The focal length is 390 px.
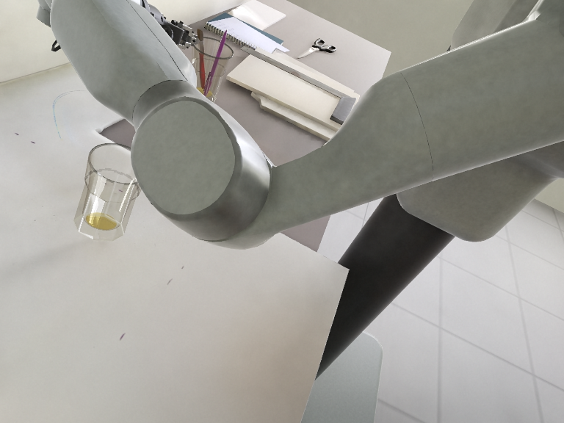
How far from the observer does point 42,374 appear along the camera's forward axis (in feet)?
1.353

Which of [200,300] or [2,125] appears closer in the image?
[200,300]

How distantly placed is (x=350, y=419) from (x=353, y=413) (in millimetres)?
20

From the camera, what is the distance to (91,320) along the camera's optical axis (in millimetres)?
466

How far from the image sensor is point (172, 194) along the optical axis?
10.94 inches

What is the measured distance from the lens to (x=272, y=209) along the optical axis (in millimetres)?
309

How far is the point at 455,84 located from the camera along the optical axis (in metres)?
0.256

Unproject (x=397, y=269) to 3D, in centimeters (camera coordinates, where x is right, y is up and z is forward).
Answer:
(19.6, -9.9, 66.4)

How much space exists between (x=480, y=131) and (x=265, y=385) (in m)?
0.379

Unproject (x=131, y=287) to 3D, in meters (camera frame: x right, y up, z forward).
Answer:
(-0.197, -0.099, 0.511)

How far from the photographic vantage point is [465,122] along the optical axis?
0.841 feet

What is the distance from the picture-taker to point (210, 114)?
0.288m

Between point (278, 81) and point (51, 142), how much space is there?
1.938 feet

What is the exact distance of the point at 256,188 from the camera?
29.0 cm

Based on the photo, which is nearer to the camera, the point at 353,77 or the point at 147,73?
the point at 147,73

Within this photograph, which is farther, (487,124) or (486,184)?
(486,184)

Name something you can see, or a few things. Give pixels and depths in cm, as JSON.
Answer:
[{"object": "drinking glass", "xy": [111, 201], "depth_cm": 51.7}, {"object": "grey steel square", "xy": [342, 107], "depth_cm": 103.3}, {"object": "scissors", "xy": [324, 48], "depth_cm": 134.9}, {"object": "cream rectangular slab", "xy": [318, 102], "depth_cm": 103.0}]

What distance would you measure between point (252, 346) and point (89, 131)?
0.467m
